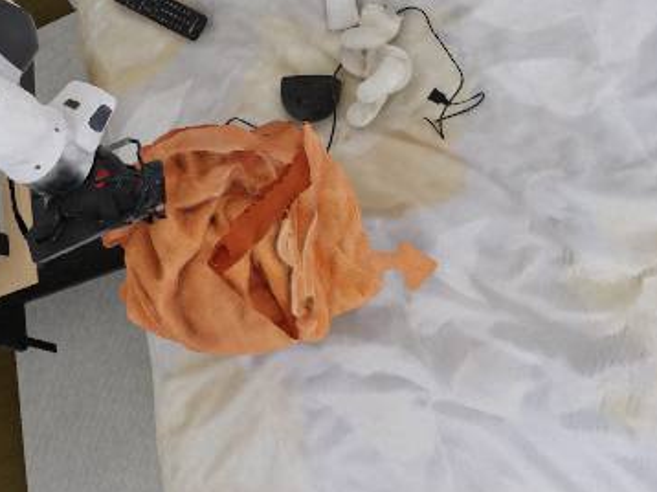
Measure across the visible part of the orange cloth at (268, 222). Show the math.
Actual size ≈ 33.3 cm
Edge pixels: (123, 299), (348, 180)
Size in pixels = √((348 - 123)² + (299 - 180)²) = 255 px
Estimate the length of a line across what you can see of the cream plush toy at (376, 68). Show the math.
Actual size ≈ 16.7 cm
Edge pixels: (368, 3), (381, 107)
Size in pixels = √((381 - 368)² + (107 - 3)²) = 105 px
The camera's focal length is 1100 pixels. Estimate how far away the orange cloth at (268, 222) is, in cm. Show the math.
Distance = focal length × actual size / size in pixels = 1100 × 33.3 / 255 = 143.6 cm
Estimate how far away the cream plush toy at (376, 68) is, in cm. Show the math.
Distance = focal length × actual size / size in pixels = 1100 × 16.7 / 105 = 175.0 cm
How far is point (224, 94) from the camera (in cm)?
183.6
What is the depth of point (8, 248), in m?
1.867
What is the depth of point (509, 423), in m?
1.433
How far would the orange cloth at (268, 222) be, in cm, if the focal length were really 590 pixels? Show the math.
Distance = focal length × actual size / size in pixels = 590 × 33.3 / 255 = 77.0 cm
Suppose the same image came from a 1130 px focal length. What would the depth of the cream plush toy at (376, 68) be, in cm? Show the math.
Distance = focal length × actual size / size in pixels = 1130 × 16.7 / 105 = 179.7 cm
